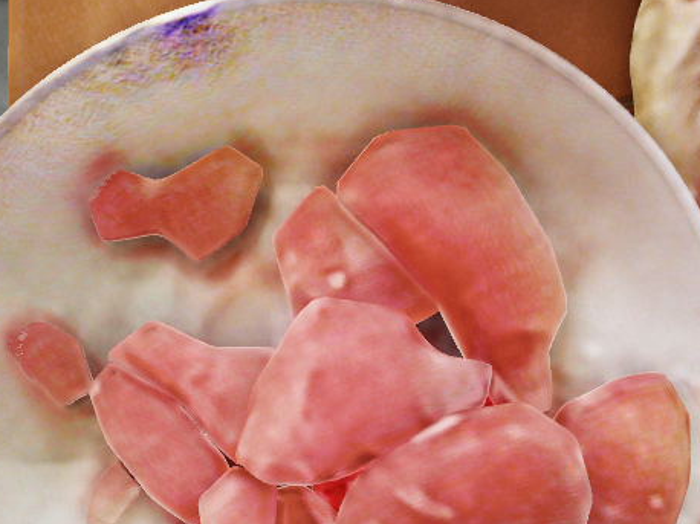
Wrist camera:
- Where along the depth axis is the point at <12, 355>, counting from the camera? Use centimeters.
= 16.7
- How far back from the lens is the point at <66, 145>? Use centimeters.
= 15.1
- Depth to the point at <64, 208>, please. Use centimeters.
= 16.2
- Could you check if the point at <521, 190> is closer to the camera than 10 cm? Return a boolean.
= False
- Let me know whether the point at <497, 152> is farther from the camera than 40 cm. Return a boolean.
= False
